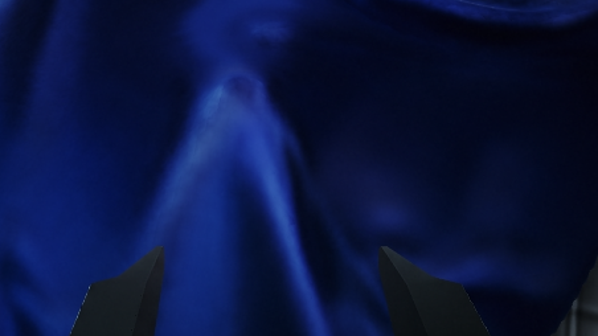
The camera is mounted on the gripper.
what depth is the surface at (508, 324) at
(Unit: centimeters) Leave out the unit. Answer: 27.6
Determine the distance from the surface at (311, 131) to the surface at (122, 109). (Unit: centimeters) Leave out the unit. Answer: 7.4
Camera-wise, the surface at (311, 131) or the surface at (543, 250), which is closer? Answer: surface at (311, 131)
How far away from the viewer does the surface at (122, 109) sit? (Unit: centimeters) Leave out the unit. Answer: 26.5
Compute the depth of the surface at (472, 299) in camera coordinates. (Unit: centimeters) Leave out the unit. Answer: 27.1
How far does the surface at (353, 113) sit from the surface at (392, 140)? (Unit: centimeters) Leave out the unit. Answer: 1.9
